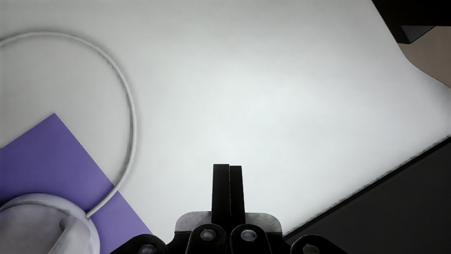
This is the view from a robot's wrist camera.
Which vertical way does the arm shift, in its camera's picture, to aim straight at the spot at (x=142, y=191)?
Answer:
Down, in the camera frame.
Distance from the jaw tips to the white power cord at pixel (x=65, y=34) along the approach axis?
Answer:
Around 275mm forward.
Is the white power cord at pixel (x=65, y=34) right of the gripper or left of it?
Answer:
Confirmed: left.
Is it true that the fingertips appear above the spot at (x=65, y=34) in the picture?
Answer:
No.
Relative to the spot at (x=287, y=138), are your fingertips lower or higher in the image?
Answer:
In the image, the fingertips appear lower than the spot at (x=287, y=138).
